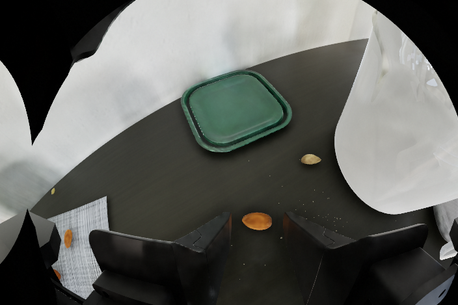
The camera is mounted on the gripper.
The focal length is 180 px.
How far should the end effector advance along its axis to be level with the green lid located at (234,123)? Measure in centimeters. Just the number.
6.1
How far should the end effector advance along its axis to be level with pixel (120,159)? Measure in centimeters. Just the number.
4.2
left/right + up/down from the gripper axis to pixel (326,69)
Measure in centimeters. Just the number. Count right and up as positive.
(9.9, 13.8)
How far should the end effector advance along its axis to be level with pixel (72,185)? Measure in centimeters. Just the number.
2.4
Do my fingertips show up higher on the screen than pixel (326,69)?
no
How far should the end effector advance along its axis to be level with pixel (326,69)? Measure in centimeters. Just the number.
12.6
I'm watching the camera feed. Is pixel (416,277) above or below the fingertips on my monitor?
below
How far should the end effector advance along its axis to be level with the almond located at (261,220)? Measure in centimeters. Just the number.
0.8
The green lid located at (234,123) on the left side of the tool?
yes
